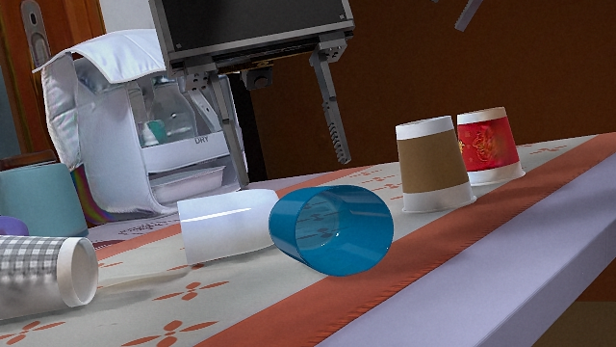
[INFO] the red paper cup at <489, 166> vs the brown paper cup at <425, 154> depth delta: 4.1 inches
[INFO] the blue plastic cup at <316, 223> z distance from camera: 23.4 inches
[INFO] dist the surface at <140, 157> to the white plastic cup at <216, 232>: 20.2 inches
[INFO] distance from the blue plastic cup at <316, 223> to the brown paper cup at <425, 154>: 5.7 inches
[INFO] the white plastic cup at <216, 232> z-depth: 25.0 inches
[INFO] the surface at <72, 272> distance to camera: 22.4 inches
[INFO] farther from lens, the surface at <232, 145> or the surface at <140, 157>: The surface at <140, 157>
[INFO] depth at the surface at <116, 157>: 44.3 inches
